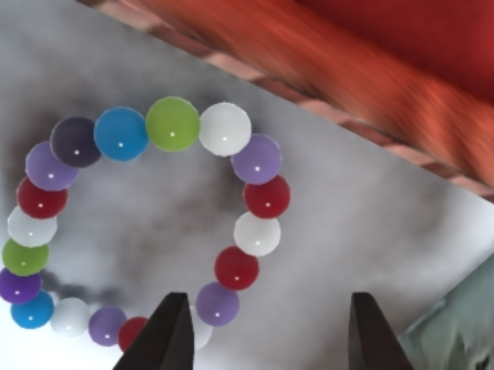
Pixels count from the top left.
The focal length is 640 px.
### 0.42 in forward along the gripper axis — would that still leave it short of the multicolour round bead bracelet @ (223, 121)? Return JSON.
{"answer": true}

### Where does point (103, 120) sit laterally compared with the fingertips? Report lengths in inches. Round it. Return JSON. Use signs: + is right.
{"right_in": -1}

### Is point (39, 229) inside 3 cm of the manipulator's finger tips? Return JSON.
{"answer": false}

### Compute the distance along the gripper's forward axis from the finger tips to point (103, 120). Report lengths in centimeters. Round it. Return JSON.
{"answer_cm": 2}

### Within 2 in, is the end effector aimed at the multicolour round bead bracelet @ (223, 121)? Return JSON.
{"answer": true}

